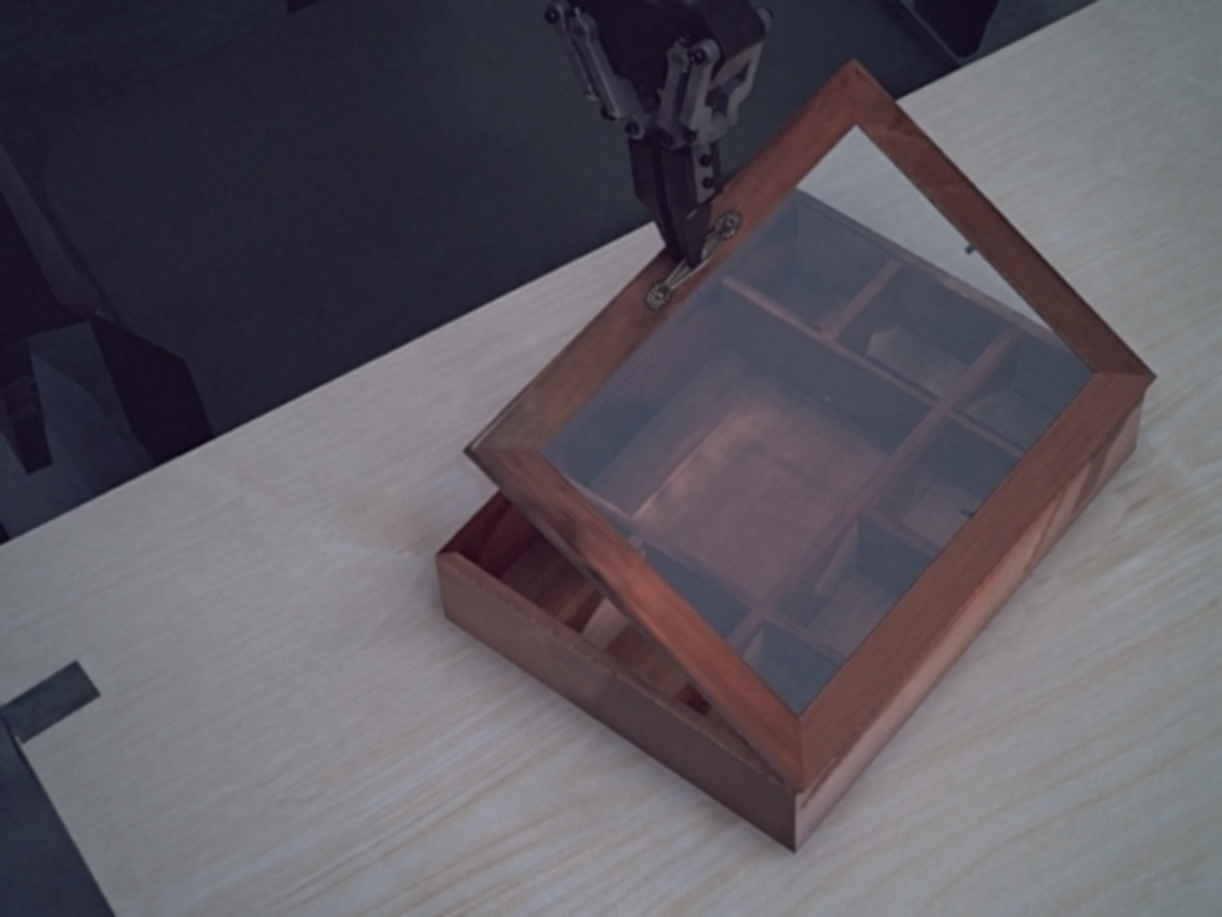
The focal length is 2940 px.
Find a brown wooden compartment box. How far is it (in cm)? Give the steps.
Pixel: (804, 527)
Edge pixels: (580, 709), (999, 211)
Size in the image = √((999 - 580)² + (709 - 211)²) = 651 px
True size ≈ 28.1 cm
Distance = focal length · true size / size in the image = 2940 · 28.1 / 651 = 126.9 cm
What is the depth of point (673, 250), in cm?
120.6
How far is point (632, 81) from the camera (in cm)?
118.7
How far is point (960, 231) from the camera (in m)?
1.273
